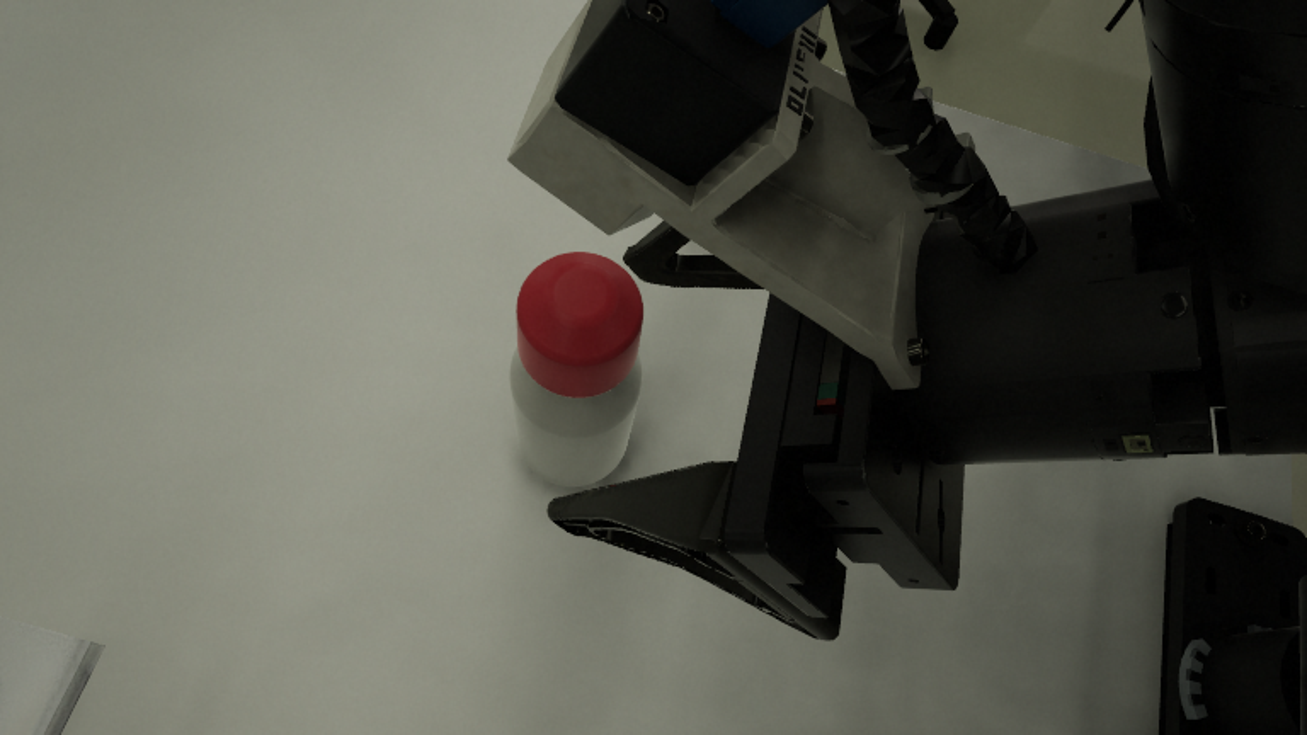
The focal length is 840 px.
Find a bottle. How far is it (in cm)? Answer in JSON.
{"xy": [587, 363], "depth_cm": 30.8}
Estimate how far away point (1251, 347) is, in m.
0.14
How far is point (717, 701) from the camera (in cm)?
41.4
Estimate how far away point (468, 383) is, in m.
0.47
